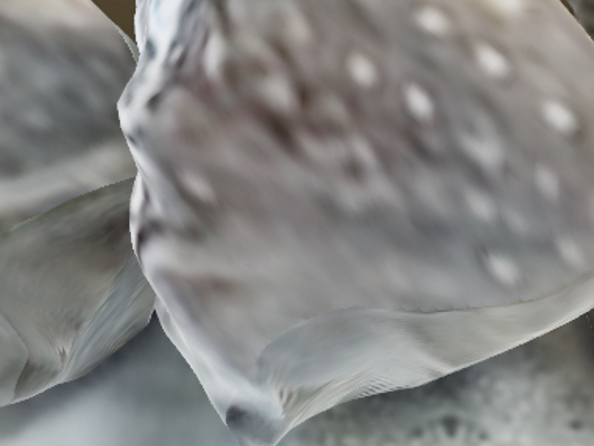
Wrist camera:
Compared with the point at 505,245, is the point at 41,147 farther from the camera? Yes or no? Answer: yes
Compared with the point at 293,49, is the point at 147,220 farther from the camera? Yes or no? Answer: yes
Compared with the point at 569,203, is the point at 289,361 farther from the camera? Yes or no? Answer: yes
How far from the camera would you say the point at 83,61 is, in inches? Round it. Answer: 6
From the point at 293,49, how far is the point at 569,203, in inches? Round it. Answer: 2
